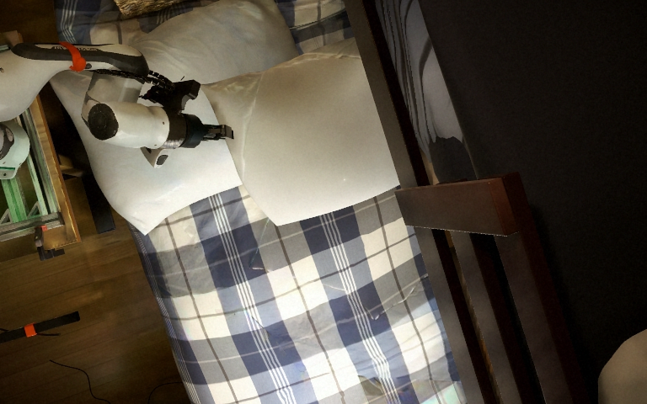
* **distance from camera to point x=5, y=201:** 154.1cm.
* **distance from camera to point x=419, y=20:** 84.0cm.
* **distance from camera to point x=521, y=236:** 65.4cm.
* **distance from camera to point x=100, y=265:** 229.1cm.
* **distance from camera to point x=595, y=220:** 73.9cm.
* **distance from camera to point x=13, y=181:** 151.0cm.
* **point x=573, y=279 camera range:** 74.0cm.
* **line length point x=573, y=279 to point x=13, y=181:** 141.7cm.
